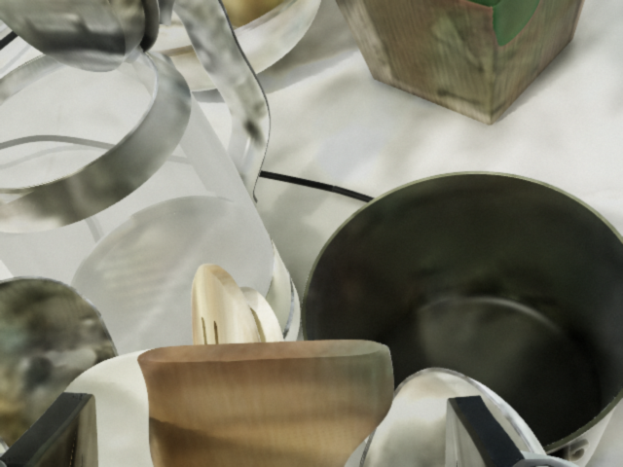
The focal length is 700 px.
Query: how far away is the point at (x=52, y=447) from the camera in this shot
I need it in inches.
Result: approximately 5.2in
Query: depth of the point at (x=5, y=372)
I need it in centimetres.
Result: approximately 27.3cm
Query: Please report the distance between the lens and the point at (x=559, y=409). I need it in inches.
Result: approximately 16.5in
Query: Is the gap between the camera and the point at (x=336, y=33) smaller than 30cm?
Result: no
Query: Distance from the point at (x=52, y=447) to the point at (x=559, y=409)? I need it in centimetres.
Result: approximately 35.4cm
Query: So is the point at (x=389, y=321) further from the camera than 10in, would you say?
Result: yes
